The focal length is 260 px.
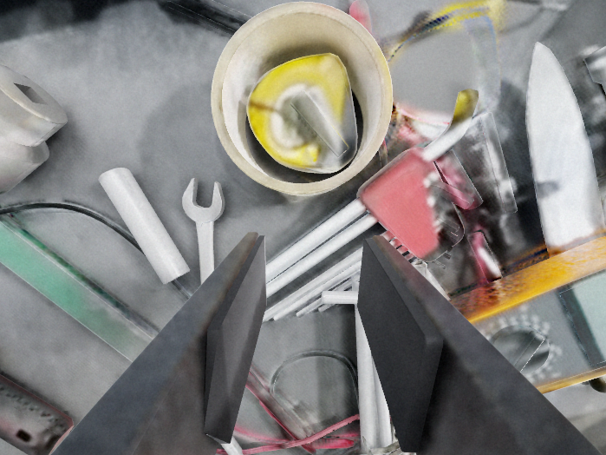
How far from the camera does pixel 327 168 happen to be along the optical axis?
15.4 cm

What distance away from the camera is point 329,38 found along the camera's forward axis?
5.58 inches

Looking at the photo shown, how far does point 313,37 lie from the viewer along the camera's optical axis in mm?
145

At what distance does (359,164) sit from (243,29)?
85 mm

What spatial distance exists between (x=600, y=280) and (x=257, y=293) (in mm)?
189

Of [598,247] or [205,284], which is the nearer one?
[205,284]

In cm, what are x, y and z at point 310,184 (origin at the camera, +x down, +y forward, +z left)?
(-2.2, 13.4, -0.4)

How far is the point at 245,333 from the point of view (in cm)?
6.5

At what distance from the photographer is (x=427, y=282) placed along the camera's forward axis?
5.9cm

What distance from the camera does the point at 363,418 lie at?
184 millimetres

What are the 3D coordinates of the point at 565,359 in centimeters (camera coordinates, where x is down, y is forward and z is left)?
(7.9, 15.4, -15.8)

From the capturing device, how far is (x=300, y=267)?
0.573 ft

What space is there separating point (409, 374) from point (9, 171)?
0.233 metres

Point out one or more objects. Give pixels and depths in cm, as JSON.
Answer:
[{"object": "small silver combination wrench", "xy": [205, 240], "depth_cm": 18.3}, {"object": "tan tape roll", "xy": [313, 31], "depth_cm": 14.0}, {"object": "green flat bar", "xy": [38, 266], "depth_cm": 18.5}, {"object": "silver knife", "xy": [557, 196], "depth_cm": 16.4}]

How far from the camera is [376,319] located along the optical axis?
72 millimetres

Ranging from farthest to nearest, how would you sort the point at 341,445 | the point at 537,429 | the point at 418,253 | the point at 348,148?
the point at 341,445 > the point at 418,253 > the point at 348,148 > the point at 537,429

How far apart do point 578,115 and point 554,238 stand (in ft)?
0.245

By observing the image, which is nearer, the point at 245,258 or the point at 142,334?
the point at 245,258
